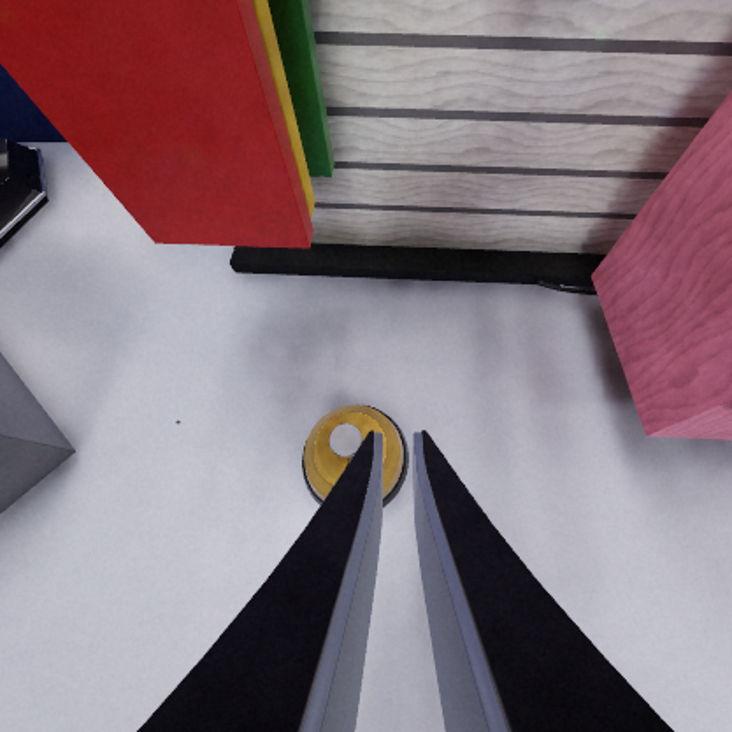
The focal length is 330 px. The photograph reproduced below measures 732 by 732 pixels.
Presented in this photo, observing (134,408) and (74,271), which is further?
(74,271)

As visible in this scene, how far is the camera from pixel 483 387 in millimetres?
185

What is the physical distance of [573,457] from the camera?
0.546 ft

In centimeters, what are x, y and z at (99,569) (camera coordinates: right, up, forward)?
(-11.5, -8.8, 16.7)

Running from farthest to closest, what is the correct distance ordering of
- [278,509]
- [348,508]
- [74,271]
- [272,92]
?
[74,271], [278,509], [272,92], [348,508]

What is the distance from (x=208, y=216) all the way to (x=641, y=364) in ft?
0.626

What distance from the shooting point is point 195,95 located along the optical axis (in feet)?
0.280

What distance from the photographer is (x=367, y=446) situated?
0.081 metres

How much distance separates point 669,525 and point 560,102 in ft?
0.649

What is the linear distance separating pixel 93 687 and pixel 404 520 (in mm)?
134

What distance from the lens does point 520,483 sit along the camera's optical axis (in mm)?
164

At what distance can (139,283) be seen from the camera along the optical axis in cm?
23.2

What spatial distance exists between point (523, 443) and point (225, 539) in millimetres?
151

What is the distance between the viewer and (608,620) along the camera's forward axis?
0.463 ft

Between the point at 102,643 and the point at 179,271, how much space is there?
0.194m

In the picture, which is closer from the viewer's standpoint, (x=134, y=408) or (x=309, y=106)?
(x=309, y=106)

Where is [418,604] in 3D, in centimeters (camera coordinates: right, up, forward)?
(2.4, -10.0, 15.0)

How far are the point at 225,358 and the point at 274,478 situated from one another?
0.076 m

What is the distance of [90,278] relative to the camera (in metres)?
0.236

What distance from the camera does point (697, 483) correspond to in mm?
156

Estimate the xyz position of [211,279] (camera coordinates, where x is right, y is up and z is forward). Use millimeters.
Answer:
(-100, 60, 229)

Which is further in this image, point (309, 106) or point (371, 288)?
point (371, 288)

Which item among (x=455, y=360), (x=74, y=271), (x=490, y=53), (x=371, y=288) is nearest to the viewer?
(x=490, y=53)
